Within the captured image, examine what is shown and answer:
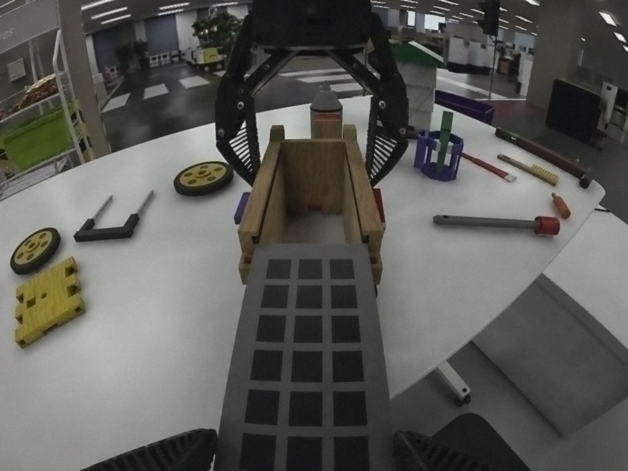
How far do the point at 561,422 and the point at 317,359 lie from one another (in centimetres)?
114.6

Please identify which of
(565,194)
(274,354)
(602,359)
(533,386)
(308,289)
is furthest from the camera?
(533,386)

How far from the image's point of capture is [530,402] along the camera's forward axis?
2.579ft

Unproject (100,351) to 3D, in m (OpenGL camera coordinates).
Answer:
(-0.164, -0.089, -0.185)

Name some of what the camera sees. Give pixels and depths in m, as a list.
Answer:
- wheel (40, 252): 0.254 m
- board (48, 289): 0.215 m
- axle (546, 227): 0.269 m
- blue cage (420, 155): 0.370 m
- wire cart (39, 24): 0.788 m

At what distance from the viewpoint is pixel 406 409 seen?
0.845m

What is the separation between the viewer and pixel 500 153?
1.508 ft

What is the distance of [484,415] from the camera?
2.581 ft

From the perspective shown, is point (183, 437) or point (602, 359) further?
point (602, 359)

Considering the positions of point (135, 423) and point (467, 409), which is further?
point (467, 409)

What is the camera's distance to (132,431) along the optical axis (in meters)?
0.142

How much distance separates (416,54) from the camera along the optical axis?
0.393 metres

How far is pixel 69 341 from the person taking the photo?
18.8 centimetres

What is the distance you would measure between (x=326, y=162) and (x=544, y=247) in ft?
0.826

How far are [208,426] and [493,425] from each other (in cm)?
102.1

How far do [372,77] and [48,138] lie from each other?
4.914ft

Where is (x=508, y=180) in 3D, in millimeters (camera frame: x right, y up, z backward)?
(279, 79, -376)

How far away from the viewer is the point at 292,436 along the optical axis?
91mm
